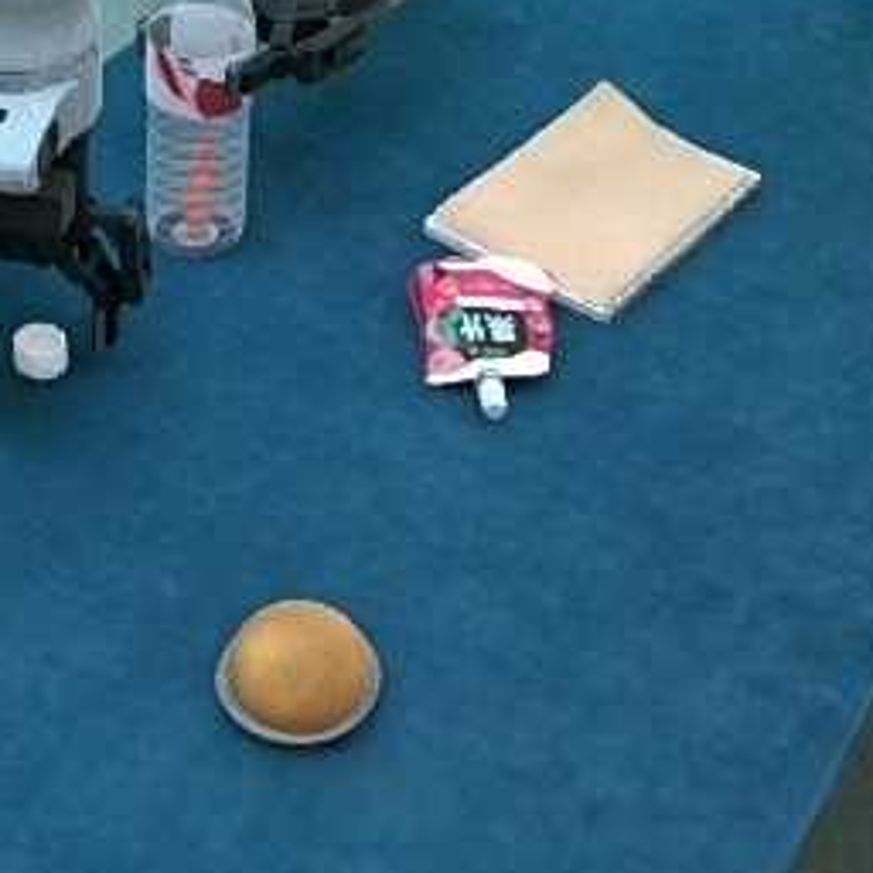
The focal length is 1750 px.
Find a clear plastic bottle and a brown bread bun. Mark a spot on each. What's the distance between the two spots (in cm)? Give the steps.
Clear plastic bottle: pixel (179, 192), depth ≈ 113.5 cm
Brown bread bun: pixel (284, 642), depth ≈ 89.5 cm
Offset across the image ≈ 29.7 cm
Depth offset = 113.5 - 89.5 = 24.0 cm
Straight-line distance = sqrt(offset across the image^2 + depth offset^2) = sqrt(29.7^2 + 24.0^2) = 38.2 cm
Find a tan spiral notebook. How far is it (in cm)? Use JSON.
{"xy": [564, 206], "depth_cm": 121.8}
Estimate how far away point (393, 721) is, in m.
0.927
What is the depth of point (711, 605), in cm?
99.0
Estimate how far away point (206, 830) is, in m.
0.877
